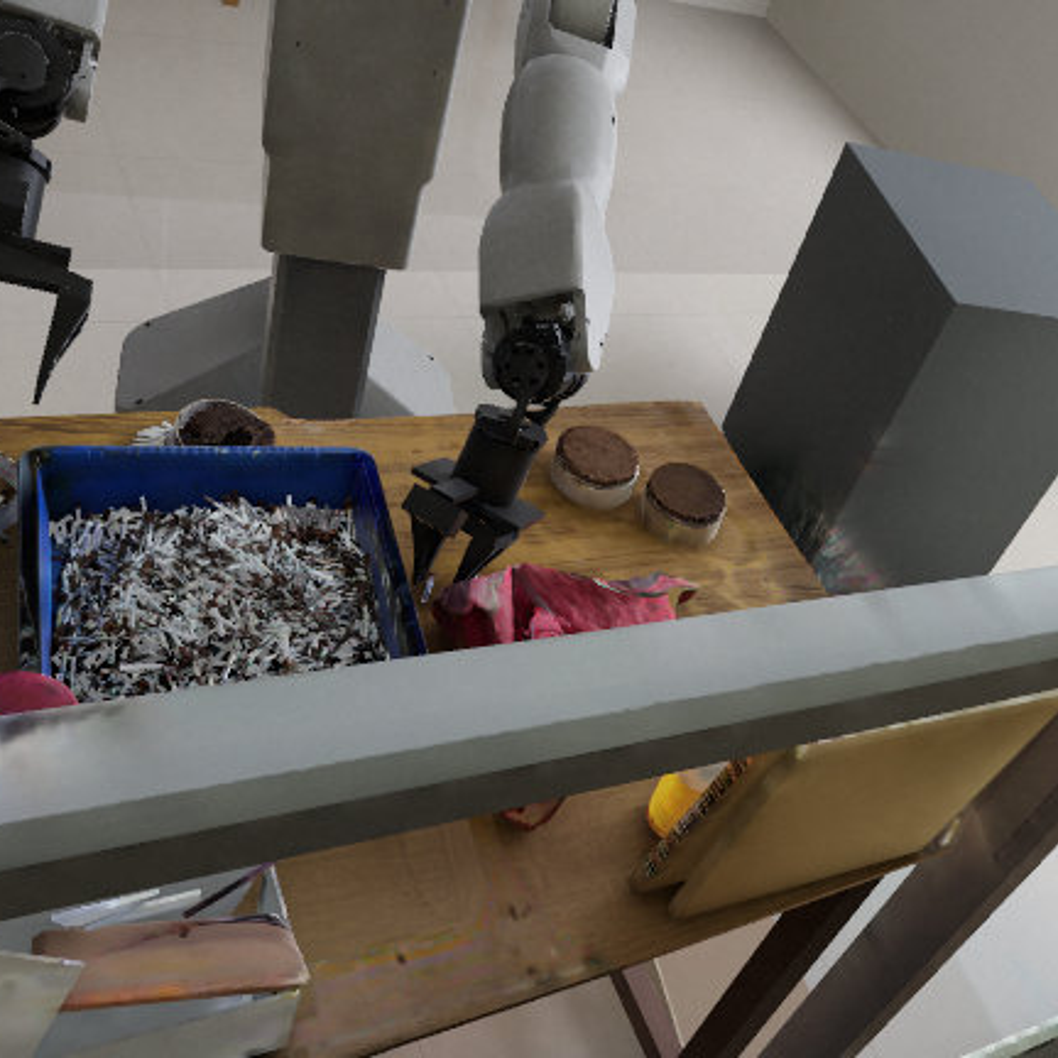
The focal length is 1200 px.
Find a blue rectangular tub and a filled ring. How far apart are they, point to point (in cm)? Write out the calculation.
Blue rectangular tub: pixel (118, 471), depth: about 94.3 cm
Filled ring: pixel (696, 513), depth: about 116.6 cm
Offset across the image: about 45.2 cm
Depth offset = 116.6 - 94.3 = 22.3 cm
Total distance = sqrt(offset across the image^2 + depth offset^2) = sqrt(45.2^2 + 22.3^2) = 50.4 cm
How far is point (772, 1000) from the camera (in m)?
1.26
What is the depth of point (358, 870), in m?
0.83
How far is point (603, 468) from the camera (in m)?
1.17
